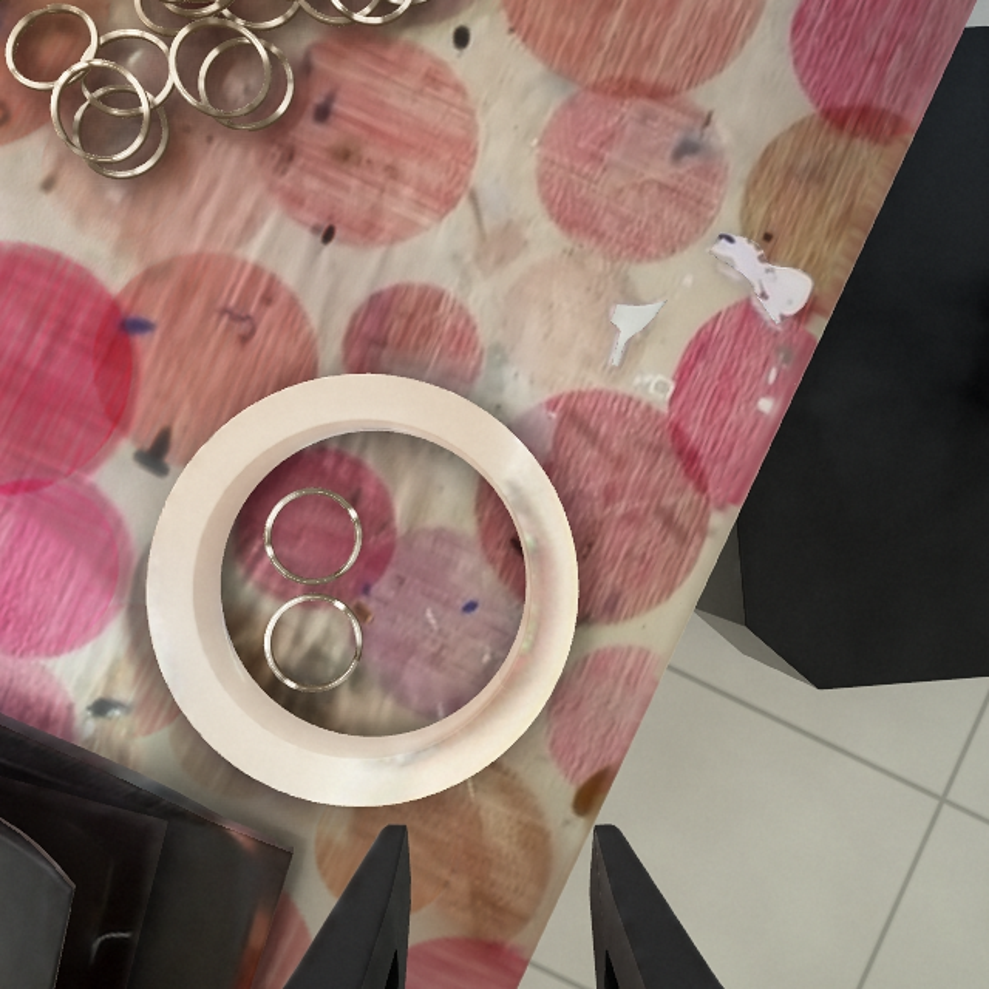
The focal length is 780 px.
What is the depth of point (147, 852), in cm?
18.0
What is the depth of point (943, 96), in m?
0.733
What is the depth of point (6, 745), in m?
0.182
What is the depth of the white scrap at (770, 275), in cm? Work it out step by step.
Physical span: about 2.6 cm
Edge pixels: (731, 235), (801, 308)
Span in pixels = sqrt((801 - 731)^2 + (308 - 235)^2) = 101 px
Depth = focal length * physical span / span in pixels = 780 * 2.6 / 101 = 20.1 cm
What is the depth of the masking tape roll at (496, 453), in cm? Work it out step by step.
Physical span: about 10.0 cm
Edge pixels: (362, 373), (362, 806)
Span in pixels = 806 - 373 = 433 px
Depth = focal length * physical span / span in pixels = 780 * 10.0 / 433 = 18.0 cm
